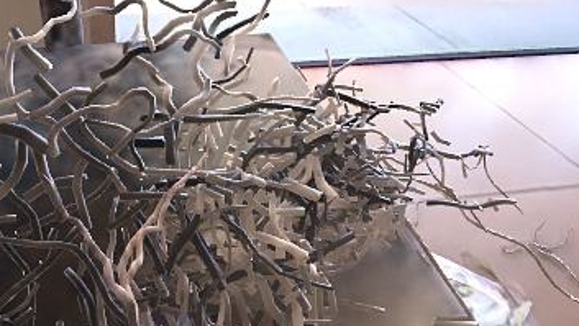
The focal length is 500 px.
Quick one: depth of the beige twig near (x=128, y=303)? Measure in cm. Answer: The camera is 14.0 centimetres from the beige twig near (x=128, y=303).
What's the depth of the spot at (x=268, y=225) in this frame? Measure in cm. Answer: Its depth is about 20.3 centimetres.
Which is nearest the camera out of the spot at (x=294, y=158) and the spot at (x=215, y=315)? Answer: The spot at (x=215, y=315) is nearer.
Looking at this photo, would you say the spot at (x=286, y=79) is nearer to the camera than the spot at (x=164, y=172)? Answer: no
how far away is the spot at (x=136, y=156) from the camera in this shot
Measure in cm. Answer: I'd estimate 18.7 centimetres.
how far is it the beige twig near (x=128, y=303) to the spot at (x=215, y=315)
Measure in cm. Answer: Just about 7.1 centimetres.
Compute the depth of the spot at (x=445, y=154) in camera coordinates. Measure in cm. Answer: Looks like 29.4 centimetres.
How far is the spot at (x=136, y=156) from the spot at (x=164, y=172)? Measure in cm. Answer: It's about 1.6 centimetres.
